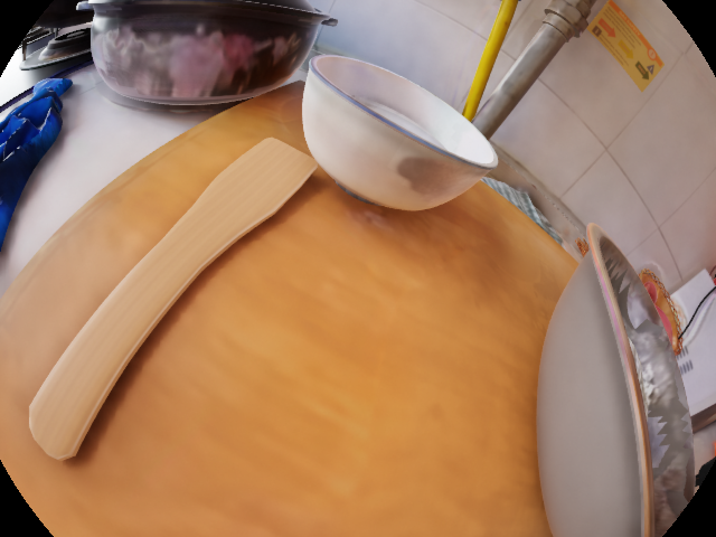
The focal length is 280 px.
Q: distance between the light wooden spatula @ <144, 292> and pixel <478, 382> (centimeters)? 16.6
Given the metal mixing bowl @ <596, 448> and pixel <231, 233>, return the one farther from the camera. pixel <231, 233>
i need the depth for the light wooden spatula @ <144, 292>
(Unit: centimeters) 8.6
